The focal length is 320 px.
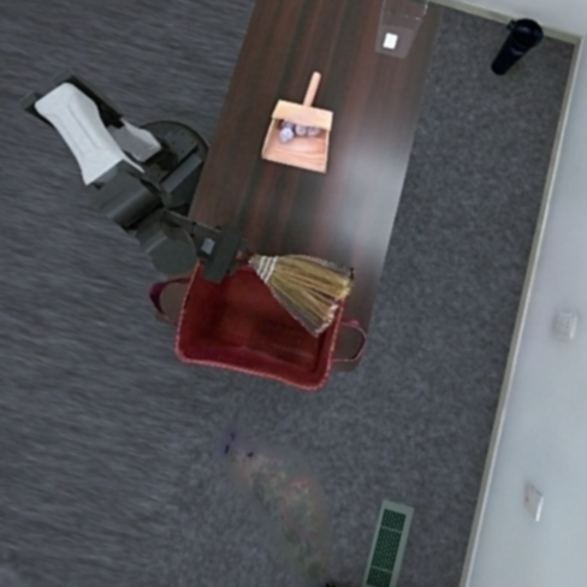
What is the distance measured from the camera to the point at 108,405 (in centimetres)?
183.1

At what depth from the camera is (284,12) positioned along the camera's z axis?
0.910 m

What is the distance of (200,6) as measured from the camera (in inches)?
65.55

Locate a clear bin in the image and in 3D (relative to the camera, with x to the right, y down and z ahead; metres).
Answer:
(391,37), at (0.295, -0.772, 0.798)

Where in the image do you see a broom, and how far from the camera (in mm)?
(297, 283), 652 mm

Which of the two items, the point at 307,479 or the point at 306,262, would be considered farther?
the point at 307,479

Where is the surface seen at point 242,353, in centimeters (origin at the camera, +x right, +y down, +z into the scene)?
(-11.9, 13.8, 90.6)

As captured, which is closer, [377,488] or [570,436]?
[570,436]

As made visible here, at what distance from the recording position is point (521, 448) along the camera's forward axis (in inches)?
53.63

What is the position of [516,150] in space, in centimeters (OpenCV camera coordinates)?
(124.7, -80.2, 147.2)

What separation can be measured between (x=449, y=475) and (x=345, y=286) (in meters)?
1.515

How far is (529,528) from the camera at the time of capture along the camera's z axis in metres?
1.248

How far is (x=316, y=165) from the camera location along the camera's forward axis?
0.919 m

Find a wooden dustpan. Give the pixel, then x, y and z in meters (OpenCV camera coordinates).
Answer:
(294, 152), at (0.011, -0.449, 0.927)

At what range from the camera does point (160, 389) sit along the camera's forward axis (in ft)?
5.885

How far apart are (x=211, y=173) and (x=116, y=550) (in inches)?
73.05

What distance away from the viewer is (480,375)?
1.574 metres

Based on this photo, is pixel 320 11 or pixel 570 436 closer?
pixel 320 11

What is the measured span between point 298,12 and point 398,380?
1.618m

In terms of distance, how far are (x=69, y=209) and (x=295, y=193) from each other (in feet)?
4.785
